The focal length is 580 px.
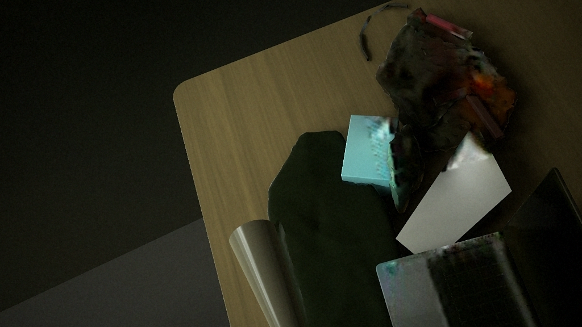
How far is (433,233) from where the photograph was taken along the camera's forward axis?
41.55 inches

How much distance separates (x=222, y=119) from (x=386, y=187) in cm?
44.6

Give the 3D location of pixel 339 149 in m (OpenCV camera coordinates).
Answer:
(0.101, -0.031, 1.222)

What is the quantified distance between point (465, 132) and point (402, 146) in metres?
0.141

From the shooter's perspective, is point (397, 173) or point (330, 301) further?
point (397, 173)

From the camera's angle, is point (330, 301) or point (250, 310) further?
point (250, 310)

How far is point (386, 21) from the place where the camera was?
1.425 metres

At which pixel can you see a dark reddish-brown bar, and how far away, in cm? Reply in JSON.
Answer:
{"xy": [498, 134], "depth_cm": 115.3}

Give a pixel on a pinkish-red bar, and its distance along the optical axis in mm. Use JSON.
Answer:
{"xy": [449, 25], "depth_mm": 1307}

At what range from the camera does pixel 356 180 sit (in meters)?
1.163

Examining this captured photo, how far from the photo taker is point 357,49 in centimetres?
140.3

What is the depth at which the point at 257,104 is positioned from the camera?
1386 millimetres

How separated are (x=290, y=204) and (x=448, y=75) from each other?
0.447 m

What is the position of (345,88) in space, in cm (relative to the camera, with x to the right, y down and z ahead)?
(12.7, -17.5, 135.5)

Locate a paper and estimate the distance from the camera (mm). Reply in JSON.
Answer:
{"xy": [445, 198], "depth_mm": 1085}

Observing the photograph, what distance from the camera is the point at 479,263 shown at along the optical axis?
3.193 feet

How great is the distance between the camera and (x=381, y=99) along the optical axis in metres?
1.321

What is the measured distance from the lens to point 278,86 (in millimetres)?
1398

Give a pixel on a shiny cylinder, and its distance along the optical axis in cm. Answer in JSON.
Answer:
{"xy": [275, 285], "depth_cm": 105.8}

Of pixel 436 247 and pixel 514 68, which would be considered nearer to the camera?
pixel 436 247

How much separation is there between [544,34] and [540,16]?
5.4 cm
